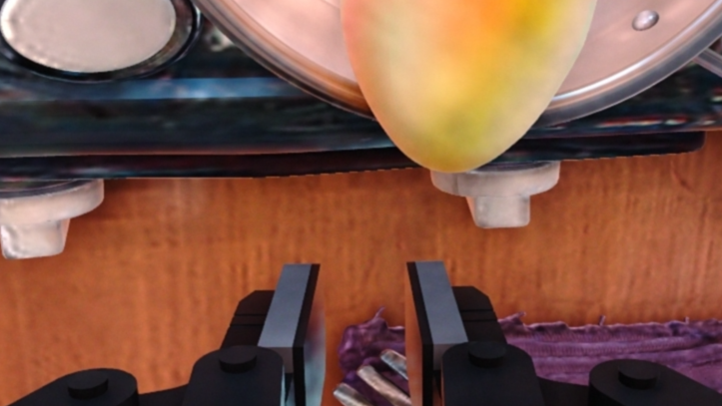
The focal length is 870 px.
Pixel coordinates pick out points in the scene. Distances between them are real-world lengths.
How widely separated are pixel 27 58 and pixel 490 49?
3.17 inches

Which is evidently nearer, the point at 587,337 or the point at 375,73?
the point at 375,73

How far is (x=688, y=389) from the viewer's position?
0.350ft

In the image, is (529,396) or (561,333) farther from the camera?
(561,333)

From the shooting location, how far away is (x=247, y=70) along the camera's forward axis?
0.147 meters

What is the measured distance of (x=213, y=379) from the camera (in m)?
0.112

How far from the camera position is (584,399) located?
115 mm

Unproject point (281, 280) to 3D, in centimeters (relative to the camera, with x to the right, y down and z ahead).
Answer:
(-1.4, 1.3, 14.7)

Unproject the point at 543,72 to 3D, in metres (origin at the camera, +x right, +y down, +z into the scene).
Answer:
(0.021, -0.015, 0.098)

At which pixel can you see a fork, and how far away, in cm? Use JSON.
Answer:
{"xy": [394, 391], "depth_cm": 19.6}

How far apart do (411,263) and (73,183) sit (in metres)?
0.065

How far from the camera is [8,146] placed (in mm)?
144

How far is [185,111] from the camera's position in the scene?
144 mm

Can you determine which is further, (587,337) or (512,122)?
(587,337)

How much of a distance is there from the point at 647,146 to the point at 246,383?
0.310 feet

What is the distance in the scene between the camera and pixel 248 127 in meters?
0.146

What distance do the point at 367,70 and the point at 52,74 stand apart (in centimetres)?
6.3

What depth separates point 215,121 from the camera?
0.476 feet
